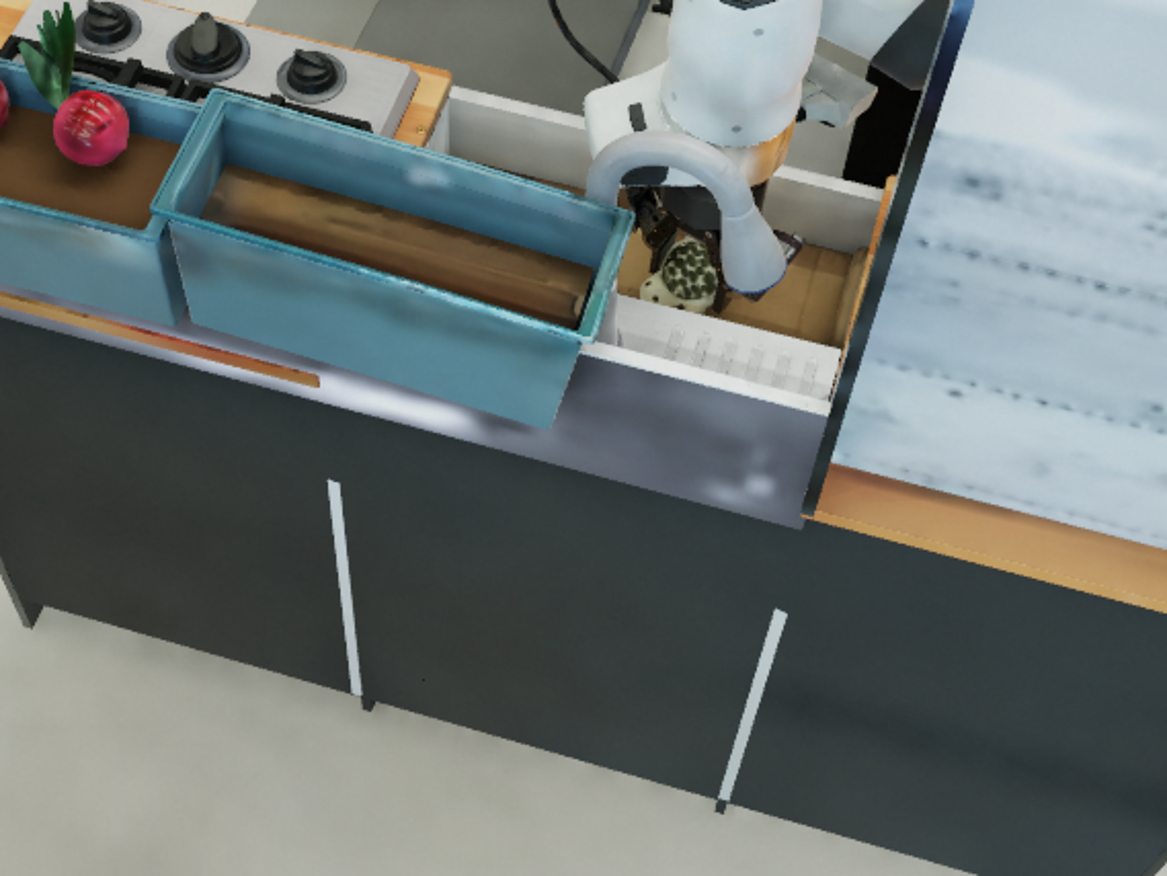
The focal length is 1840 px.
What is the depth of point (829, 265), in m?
1.370
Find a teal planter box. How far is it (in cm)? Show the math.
Pixel: (366, 296)
Endpoints: (158, 190), (600, 323)
Span in the image = sqrt((600 - 158)^2 + (323 - 190)^2) = 462 px
Physical span: about 26.3 cm
Depth = focal length * physical span / span in the image = 1840 * 26.3 / 462 = 104.7 cm
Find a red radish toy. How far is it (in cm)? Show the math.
Pixel: (105, 124)
Endpoints: (37, 25), (108, 162)
Span in the image = sqrt((108 - 37)^2 + (162 - 25)^2) = 154 px
Physical span: about 8.9 cm
Depth = focal length * physical span / span in the image = 1840 * 8.9 / 154 = 106.3 cm
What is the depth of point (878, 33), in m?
1.092
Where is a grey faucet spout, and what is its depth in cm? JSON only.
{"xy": [741, 234], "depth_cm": 106.5}
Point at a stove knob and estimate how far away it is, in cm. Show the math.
Pixel: (206, 42)
Endpoints: (185, 69), (228, 26)
Span in the image = sqrt((228 - 185)^2 + (69 - 26)^2) = 61 px
Physical span: about 4.6 cm
Depth = focal length * physical span / span in the image = 1840 * 4.6 / 61 = 138.8 cm
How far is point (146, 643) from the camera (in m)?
1.753
